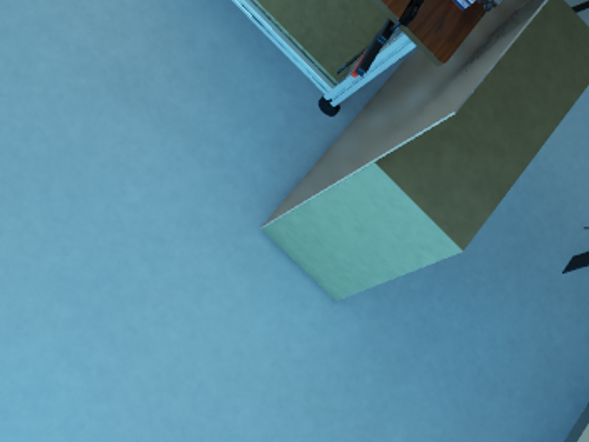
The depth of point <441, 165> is 2.4 m.
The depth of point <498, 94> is 2.5 m.
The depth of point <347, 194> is 2.5 m.
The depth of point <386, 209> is 2.4 m.
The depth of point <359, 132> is 2.8 m.
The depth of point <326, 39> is 2.9 m.
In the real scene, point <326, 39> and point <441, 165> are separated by 0.6 m, point to point.
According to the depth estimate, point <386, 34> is 2.3 m from the camera.
